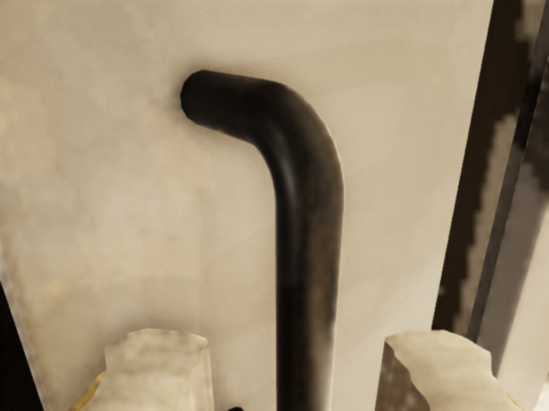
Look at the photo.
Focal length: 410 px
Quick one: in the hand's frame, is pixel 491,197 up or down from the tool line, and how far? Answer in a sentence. The gripper's vertical error to pixel 491,197, expressed in its own frame, is 81 millimetres down.
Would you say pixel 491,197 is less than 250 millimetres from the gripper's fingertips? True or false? False
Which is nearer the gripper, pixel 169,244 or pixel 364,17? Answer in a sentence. Measured against pixel 364,17 and pixel 169,244, the gripper tips sit closer to pixel 169,244.
